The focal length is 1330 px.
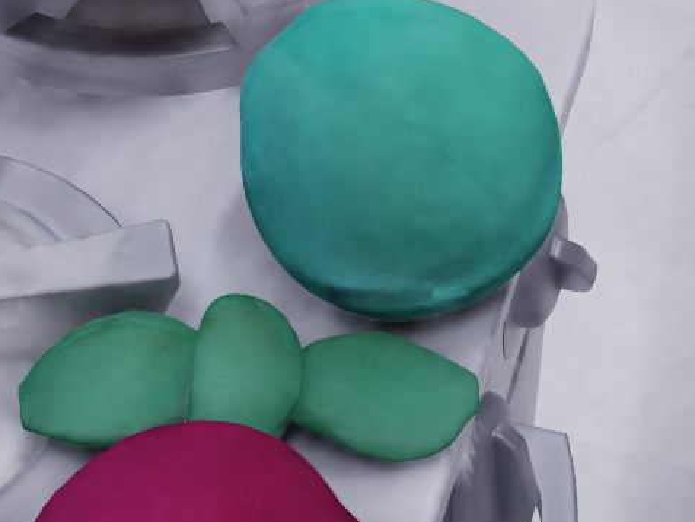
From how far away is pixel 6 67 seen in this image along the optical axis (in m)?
0.350

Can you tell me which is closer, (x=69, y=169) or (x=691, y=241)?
(x=69, y=169)

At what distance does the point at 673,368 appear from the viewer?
84.0 cm

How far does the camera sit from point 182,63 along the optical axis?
1.102 ft

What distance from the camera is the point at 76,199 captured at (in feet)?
0.975

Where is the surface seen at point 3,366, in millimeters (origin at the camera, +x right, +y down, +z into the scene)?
(-68, 21, 266)

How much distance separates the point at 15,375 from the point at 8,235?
48 mm

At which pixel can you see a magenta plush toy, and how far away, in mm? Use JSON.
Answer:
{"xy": [179, 439], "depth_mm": 214}

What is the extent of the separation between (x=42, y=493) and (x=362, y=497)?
0.059m

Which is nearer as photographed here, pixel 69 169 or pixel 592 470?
pixel 69 169

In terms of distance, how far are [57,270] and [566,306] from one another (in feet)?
2.140

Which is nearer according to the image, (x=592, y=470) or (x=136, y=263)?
(x=136, y=263)

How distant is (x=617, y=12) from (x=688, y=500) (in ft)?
1.649

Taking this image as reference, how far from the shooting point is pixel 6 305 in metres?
0.258

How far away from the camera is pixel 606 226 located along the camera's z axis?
93.6cm

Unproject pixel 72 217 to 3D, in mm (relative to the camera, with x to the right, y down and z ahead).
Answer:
(-60, -9, 293)

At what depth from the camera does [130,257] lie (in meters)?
0.264

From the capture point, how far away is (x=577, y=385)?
832 mm
